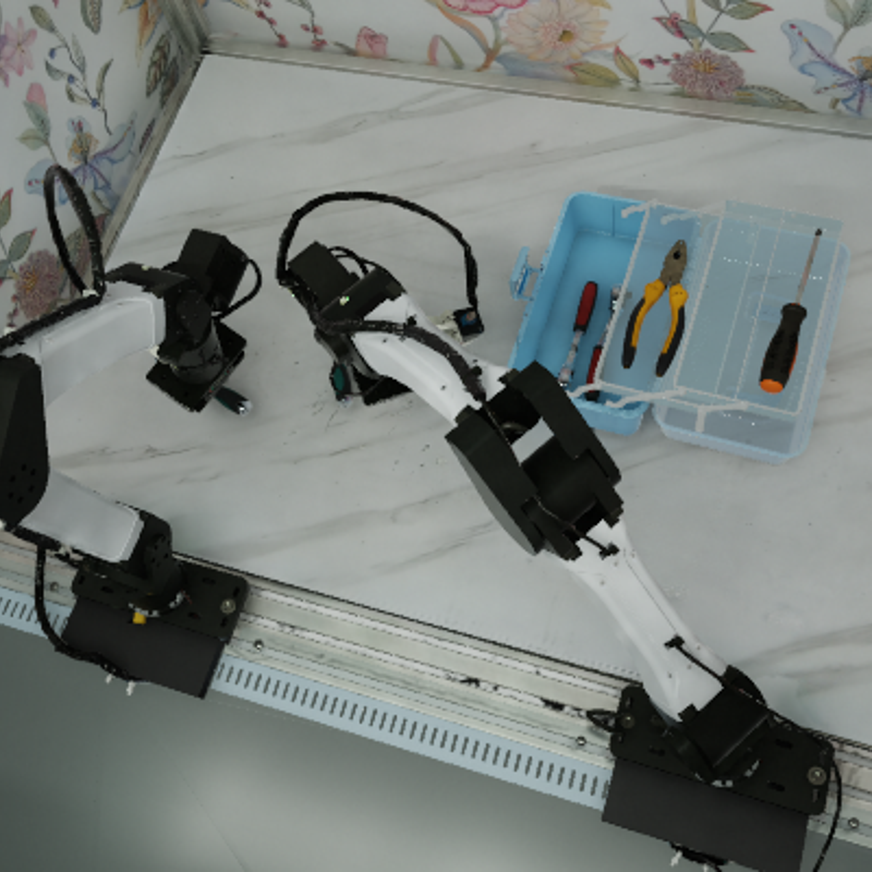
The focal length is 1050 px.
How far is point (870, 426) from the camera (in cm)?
112.7
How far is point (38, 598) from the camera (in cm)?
117.7
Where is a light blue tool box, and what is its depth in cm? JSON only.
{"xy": [742, 319], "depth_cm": 108.5}
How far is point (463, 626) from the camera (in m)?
1.11
